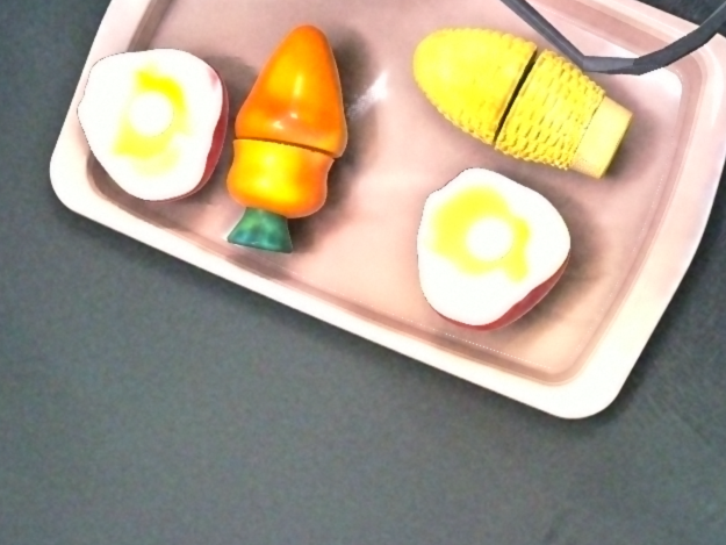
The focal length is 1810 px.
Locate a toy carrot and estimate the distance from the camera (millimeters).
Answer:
(264, 193), 609 millimeters

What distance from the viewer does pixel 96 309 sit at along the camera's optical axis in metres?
0.640

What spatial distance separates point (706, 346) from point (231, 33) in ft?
0.667

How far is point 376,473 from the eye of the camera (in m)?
0.621

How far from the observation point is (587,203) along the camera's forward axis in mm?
635

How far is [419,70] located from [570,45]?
14.4 cm

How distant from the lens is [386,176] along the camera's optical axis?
642 mm

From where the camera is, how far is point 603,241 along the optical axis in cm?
63.2

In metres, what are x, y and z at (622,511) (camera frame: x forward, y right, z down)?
(0.612, 0.087, 0.081)

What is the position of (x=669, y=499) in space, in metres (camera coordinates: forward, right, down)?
(0.612, 0.104, 0.077)

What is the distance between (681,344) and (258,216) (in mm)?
152

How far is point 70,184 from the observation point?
638 mm

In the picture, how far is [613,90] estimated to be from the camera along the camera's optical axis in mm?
644

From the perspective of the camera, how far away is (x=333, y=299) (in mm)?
629

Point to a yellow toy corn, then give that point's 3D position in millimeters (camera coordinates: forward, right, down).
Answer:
(565, 123), at (608, 68, -50)

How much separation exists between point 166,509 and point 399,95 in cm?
16.7
